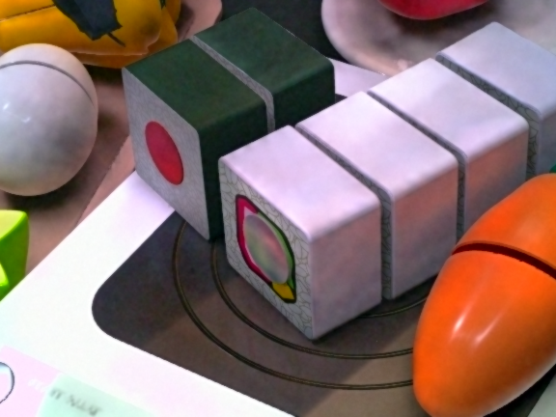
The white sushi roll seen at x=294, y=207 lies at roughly 371 millimeters from the camera.
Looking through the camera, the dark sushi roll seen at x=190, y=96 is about 404 millimeters away.
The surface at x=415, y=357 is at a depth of 358 millimeters.
